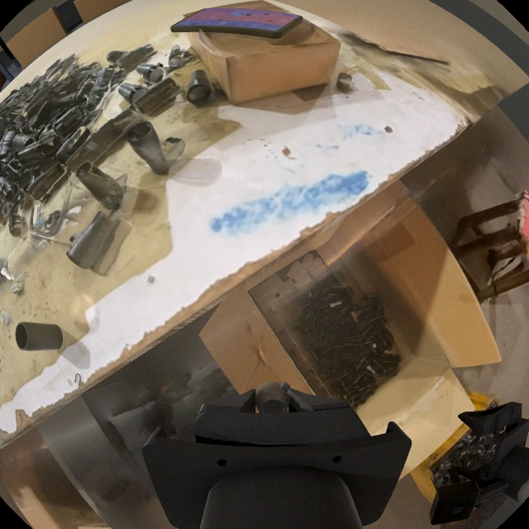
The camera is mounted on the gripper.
[request] Looking at the image, is the dark fitting at <162, 95> situated on the gripper's left or right?
[reply] left
